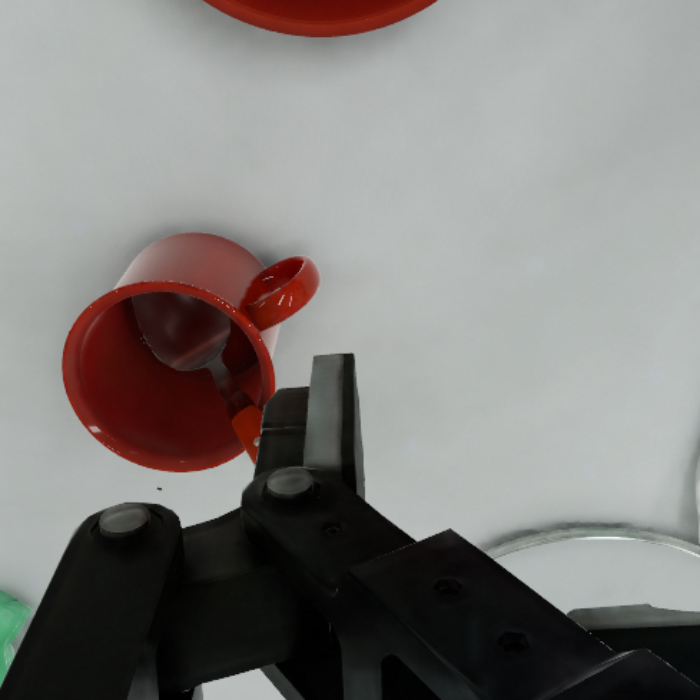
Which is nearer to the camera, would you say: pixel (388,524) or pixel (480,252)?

Pixel (388,524)

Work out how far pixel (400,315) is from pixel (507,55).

13.3 centimeters

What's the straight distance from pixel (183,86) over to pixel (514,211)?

16.2 centimeters

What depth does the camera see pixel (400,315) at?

50.6 centimeters

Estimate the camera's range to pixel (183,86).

46.2 centimeters

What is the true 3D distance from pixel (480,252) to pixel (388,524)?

38.9 centimeters

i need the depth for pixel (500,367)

51.5 centimeters

